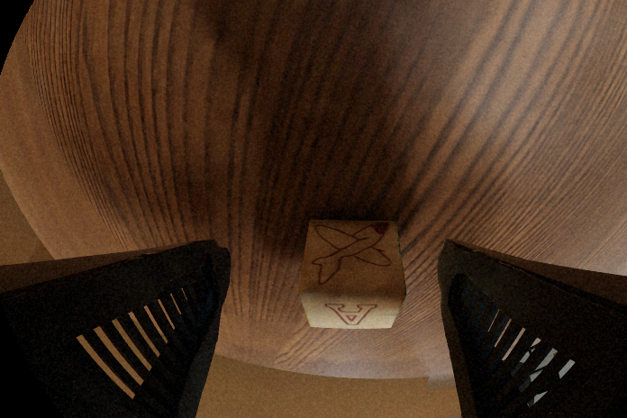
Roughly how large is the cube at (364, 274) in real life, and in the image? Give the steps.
True span ≈ 3.0 cm
Endpoints: (300, 274), (404, 274)
Span in the image = 404 - 300 = 104 px
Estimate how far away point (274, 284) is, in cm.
12.0
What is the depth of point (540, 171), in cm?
7.2
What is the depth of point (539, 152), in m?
0.068
